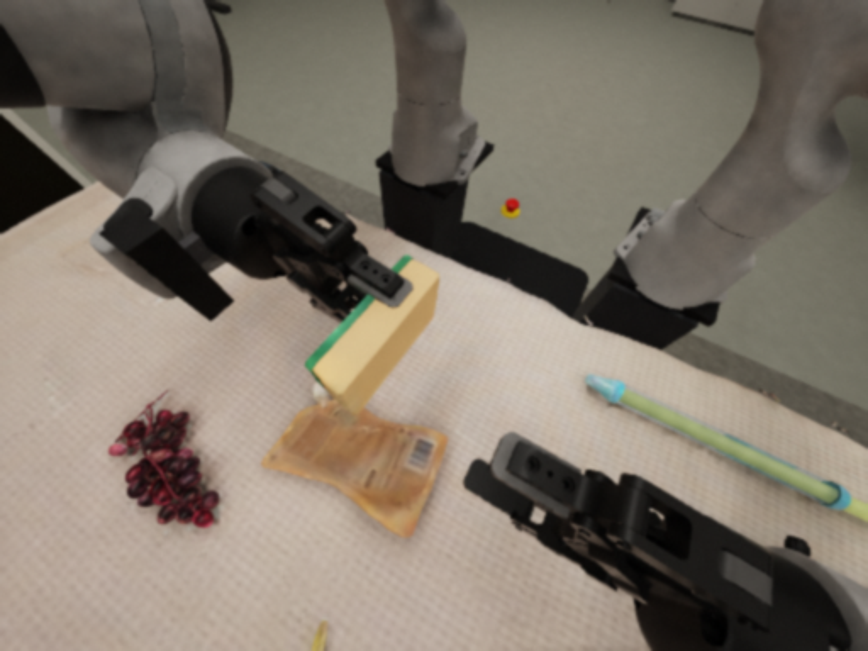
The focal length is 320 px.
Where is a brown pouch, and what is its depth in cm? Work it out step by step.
Pixel: (339, 438)
Opposite edges: (293, 420), (431, 489)
Size in the image = sqrt((431 - 293)^2 + (489 - 420)^2) = 154 px
True size: about 18.6 cm
Distance = focal length * true size / size in the image = 320 * 18.6 / 154 = 38.6 cm
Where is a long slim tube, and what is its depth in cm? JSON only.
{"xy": [760, 461], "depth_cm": 38.7}
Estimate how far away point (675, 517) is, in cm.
12.5
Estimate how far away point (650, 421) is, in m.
0.432
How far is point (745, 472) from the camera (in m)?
0.406
